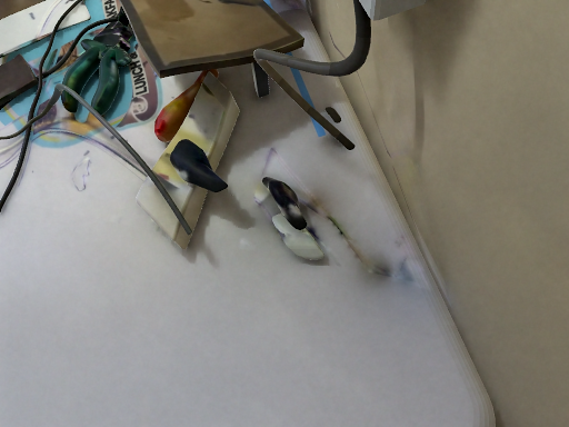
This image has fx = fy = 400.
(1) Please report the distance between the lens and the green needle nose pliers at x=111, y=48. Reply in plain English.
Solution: About 49.5 cm.
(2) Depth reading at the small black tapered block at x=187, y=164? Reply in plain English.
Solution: Somewhere near 38.3 cm.
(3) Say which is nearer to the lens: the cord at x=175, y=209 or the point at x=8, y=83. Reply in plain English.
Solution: That's the cord at x=175, y=209.
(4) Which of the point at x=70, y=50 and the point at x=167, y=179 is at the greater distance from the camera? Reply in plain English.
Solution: Probably the point at x=70, y=50.
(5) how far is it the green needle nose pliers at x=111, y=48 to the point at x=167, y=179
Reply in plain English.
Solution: 22.2 cm or so.
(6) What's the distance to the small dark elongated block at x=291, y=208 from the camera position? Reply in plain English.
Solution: Approximately 37.1 cm.
